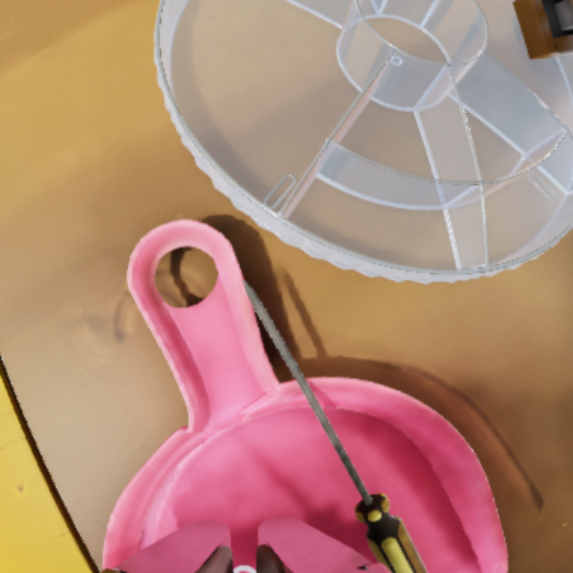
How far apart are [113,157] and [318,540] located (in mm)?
188

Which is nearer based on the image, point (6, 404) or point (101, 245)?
point (101, 245)

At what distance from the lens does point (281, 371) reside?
19.5 centimetres

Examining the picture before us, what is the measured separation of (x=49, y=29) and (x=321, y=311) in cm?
20.9

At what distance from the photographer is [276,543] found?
0.520ft

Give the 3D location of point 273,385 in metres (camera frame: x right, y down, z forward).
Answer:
(-0.005, 0.036, 0.166)

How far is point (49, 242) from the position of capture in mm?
193

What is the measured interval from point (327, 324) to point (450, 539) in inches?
4.74

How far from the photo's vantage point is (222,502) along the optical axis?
0.604 ft

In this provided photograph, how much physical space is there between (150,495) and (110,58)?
0.21 meters

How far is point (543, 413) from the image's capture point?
0.668ft

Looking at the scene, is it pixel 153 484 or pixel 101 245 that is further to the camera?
pixel 101 245

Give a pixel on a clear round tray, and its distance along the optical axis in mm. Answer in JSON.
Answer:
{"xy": [447, 148], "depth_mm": 189}

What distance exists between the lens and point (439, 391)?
20.0 cm

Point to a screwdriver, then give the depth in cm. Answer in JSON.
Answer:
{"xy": [385, 546], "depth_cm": 16.5}

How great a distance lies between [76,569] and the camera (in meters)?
0.27

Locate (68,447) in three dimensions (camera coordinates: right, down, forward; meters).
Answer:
(-0.098, 0.070, 0.183)

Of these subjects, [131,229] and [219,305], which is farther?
[131,229]

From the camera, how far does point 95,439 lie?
18.5cm
